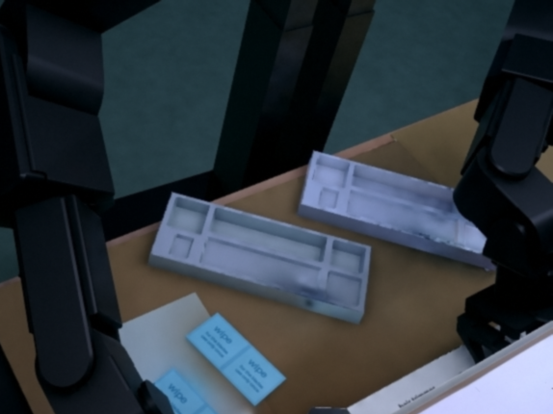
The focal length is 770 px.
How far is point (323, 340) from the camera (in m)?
0.861
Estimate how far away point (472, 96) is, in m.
2.349
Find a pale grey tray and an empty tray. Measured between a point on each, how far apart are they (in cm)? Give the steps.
Pale grey tray: at (358, 195), depth ≈ 98.1 cm
Empty tray: at (255, 251), depth ≈ 90.3 cm
Offset in the image plane ≈ 15.4 cm
Depth offset = 98.1 - 90.3 = 7.8 cm
Straight-line distance = √(offset in the image plane² + depth offset²) = √(15.4² + 7.8²) = 17.3 cm
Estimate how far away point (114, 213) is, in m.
1.580
